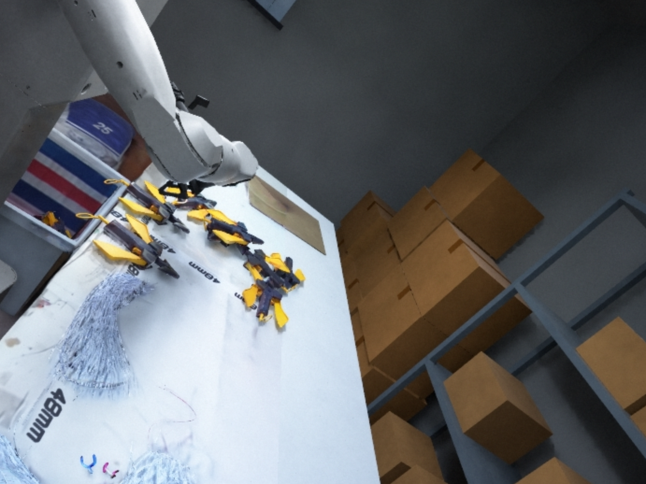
The camera's distance to the toy @ <231, 230> comes out to 1.6 meters.
The camera's distance to the cardboard sheet @ <296, 215> comes out to 2.4 meters.
The camera's distance to the spot at <366, 306> comes out to 3.0 meters.
